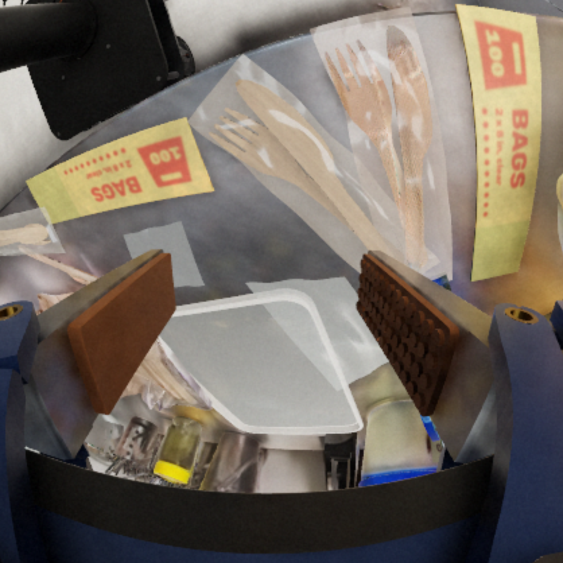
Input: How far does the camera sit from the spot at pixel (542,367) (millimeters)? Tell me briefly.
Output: Close to 23 mm.
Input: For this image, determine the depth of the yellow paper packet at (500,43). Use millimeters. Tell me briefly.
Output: Maybe 96 mm.
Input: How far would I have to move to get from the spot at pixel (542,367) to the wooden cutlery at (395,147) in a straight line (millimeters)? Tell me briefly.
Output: About 154 mm.
